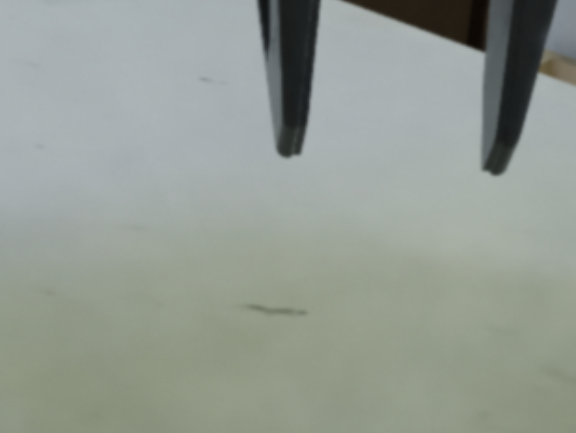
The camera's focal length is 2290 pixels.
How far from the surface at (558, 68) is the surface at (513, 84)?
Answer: 40.9 cm
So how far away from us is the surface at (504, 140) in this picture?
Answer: 28.4 cm
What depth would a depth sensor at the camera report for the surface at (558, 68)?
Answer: 68.5 cm
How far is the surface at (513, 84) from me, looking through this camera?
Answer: 28.1 cm
